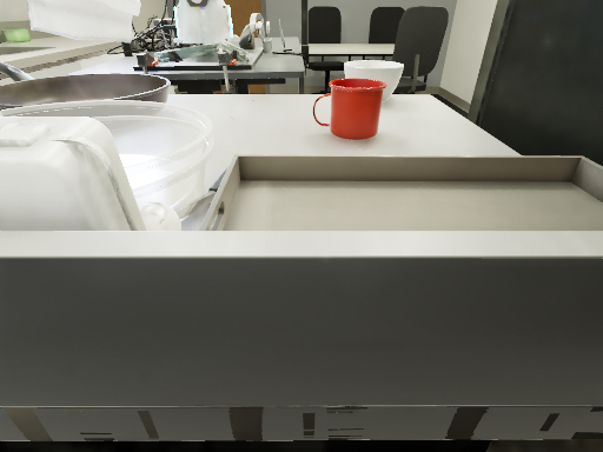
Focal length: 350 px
From where this photo was taken, how far away is the red cup at (348,101)? -> The estimated depth of the red cup at (348,101) from the camera is 533 mm.
The point at (200,101) is how far from the camera? -> The point at (200,101) is at a depth of 794 mm.
Looking at this photo, what's the depth of the point at (214,236)? -> The point at (214,236) lies at roughly 147 mm from the camera.
how far between the point at (191,406) and the red cup at (348,101) -> The segment joining the point at (191,406) and the red cup at (348,101) has a length of 467 mm.
If I drew a straight line from the point at (279,325) to the point at (5,131), how long would it be? -> The straight-line distance between the point at (279,325) and the point at (5,131) is 159 mm.
Could you tell me how far apart the point at (200,101) and the point at (214,236) really are? -> The estimated distance from the point at (214,236) to the point at (200,101) is 733 mm.
Please give distance of the point at (117,345) from the point at (437,339). -> As the crow flies, the point at (117,345) to the point at (437,339) is 147 mm.
From the viewpoint of this shot, is the point at (437,339) under 400 mm away? -> Yep.
